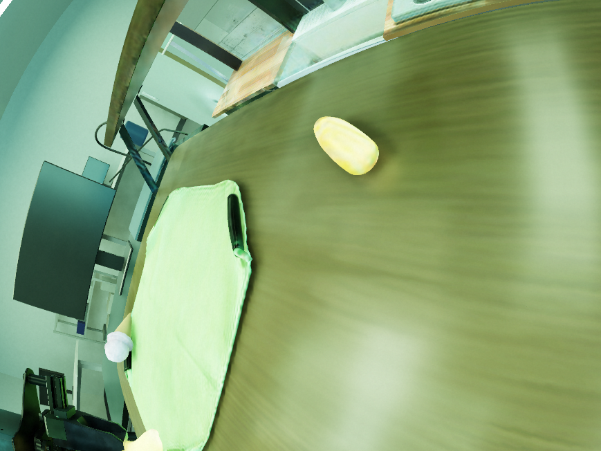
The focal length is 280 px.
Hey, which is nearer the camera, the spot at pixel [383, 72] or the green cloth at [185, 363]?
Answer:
The spot at pixel [383, 72]
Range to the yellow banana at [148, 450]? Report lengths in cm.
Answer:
10.7 centimetres
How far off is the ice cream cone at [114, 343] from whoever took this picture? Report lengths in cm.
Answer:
29.5 centimetres
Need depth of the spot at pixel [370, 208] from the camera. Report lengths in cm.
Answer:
12.0 centimetres
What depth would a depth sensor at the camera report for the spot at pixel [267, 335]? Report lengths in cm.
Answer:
14.3 centimetres
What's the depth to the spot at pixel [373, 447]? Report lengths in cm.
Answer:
8.2 centimetres
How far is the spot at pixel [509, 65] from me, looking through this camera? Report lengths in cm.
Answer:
8.3 centimetres
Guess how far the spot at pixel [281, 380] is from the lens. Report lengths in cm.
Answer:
12.5 centimetres
